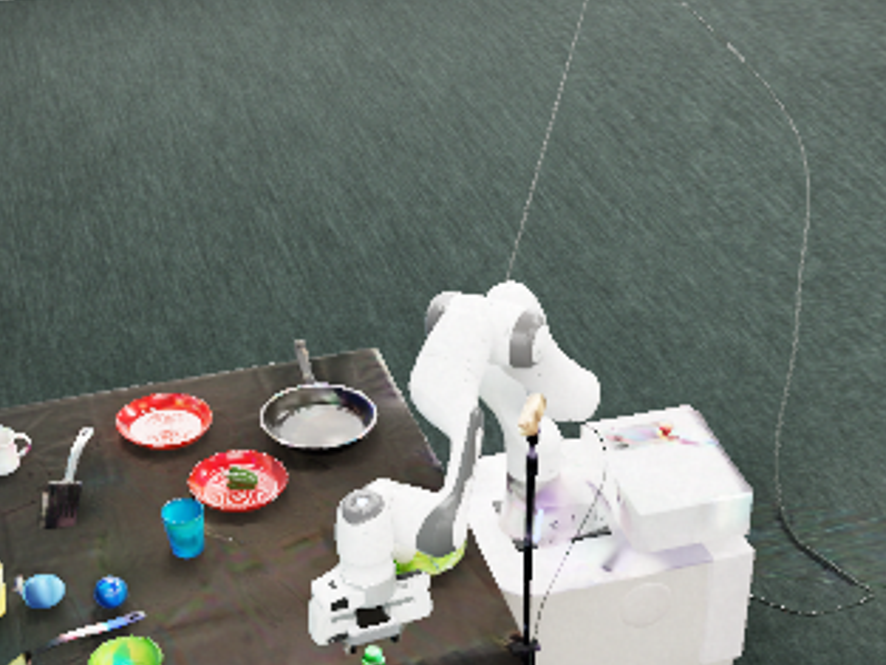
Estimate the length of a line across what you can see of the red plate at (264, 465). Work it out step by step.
Physical span ≈ 18.2 cm
Edge pixels: (190, 481), (285, 481)
Span in pixels = 285 - 190 = 95 px
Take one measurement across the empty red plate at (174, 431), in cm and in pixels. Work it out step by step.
Physical span ≈ 18.2 cm
Edge pixels: (116, 421), (208, 421)
Span in pixels = 208 - 116 = 92 px
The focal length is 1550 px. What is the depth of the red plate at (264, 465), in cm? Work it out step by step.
Distance from the camera = focal length * physical span / span in pixels = 1550 * 18.2 / 95 = 296.9 cm
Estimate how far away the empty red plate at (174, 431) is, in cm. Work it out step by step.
Distance from the camera = focal length * physical span / span in pixels = 1550 * 18.2 / 92 = 306.6 cm
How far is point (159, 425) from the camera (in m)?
3.154
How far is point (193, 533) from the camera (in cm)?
280.0
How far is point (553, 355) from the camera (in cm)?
286.8
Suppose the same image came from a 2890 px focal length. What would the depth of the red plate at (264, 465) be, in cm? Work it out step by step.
Distance from the camera = focal length * physical span / span in pixels = 2890 * 18.2 / 95 = 553.7 cm
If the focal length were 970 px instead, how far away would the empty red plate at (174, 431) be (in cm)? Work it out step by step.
Distance from the camera = focal length * physical span / span in pixels = 970 * 18.2 / 92 = 191.9 cm
